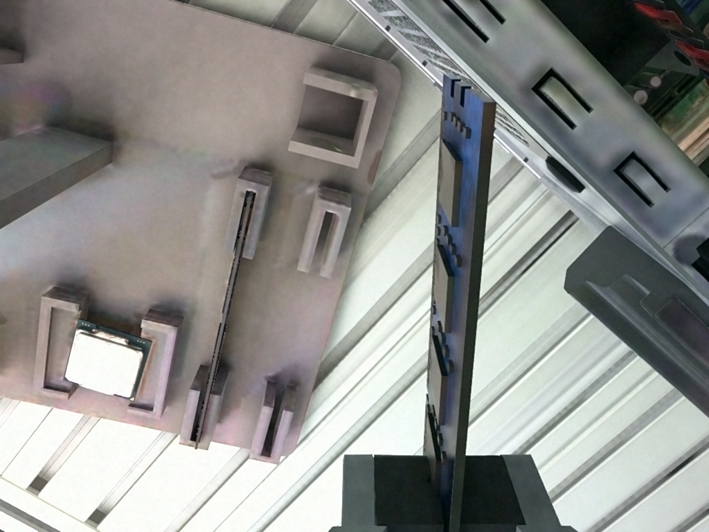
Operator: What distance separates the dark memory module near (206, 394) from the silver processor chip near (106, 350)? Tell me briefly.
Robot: The distance is about 0.056 m.
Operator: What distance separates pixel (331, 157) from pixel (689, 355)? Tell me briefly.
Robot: The distance is about 0.142 m.
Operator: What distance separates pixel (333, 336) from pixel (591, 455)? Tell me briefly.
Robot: The distance is about 0.168 m.
